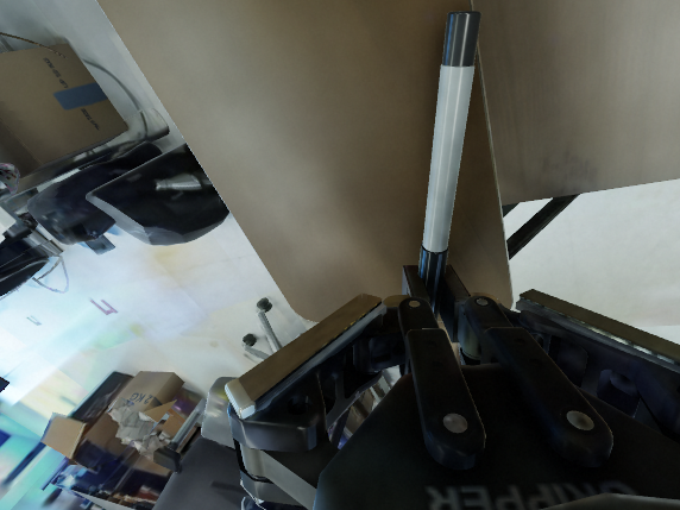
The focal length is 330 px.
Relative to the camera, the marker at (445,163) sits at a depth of 11 cm.
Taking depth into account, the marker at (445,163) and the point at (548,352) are 8 cm apart.
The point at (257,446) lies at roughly 8 cm from the camera.
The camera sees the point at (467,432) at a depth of 7 cm.
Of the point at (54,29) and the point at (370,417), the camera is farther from the point at (54,29).
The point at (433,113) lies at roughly 13 cm from the camera.
